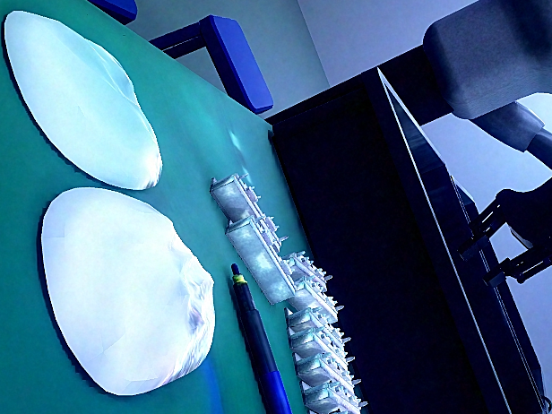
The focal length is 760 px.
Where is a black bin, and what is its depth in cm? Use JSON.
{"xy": [418, 399], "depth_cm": 85.6}
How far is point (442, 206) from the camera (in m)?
1.440
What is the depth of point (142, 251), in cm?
46.1
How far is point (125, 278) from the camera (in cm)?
44.1
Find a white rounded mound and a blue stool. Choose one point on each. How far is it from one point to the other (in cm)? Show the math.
White rounded mound: at (67, 83), depth ≈ 47.8 cm
Blue stool: at (227, 58), depth ≈ 206.2 cm
Difference across the image ≈ 46.4 cm
Depth difference = 206.2 − 47.8 = 158.4 cm
Total distance = √(difference across the image² + depth difference²) = √(46.4² + 158.4²) = 165.1 cm
